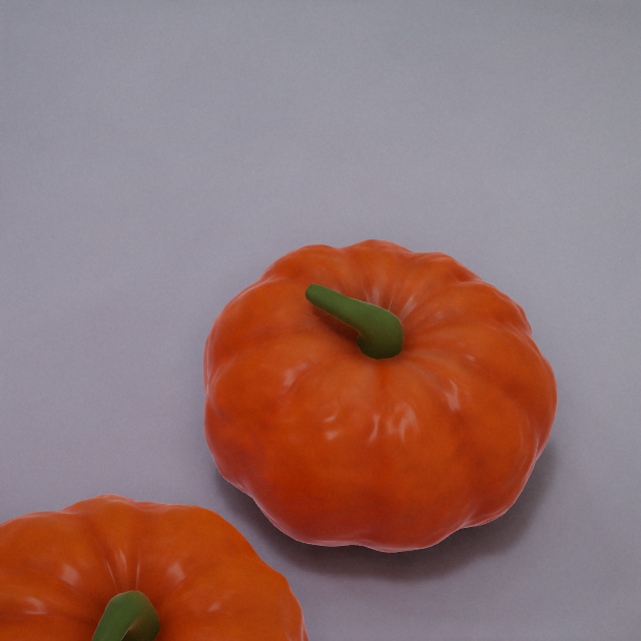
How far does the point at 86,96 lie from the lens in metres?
0.54

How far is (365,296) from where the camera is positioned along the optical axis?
0.41 metres

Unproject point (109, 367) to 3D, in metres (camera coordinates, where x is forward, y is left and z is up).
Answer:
(0.458, 0.056, -0.012)

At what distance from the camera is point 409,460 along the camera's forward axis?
1.267 feet

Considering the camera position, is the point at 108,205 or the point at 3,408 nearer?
the point at 3,408

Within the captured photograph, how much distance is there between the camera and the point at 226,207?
504 millimetres

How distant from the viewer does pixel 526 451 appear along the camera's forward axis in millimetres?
400

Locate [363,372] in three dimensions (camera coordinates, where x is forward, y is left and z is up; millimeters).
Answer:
(395, -10, -12)

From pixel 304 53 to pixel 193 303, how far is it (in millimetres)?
118

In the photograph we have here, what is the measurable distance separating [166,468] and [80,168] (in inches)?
4.60

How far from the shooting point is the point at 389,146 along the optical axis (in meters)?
0.53

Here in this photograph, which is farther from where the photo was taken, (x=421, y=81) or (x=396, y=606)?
(x=421, y=81)

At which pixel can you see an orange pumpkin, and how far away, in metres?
(372,438), 0.388 metres

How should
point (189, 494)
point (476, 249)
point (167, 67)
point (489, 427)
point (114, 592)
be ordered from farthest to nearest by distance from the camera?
point (167, 67), point (476, 249), point (189, 494), point (489, 427), point (114, 592)

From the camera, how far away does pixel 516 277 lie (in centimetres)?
49.0

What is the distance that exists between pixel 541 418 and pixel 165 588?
0.350 feet

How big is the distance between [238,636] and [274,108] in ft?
0.77

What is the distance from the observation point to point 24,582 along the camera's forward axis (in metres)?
0.34
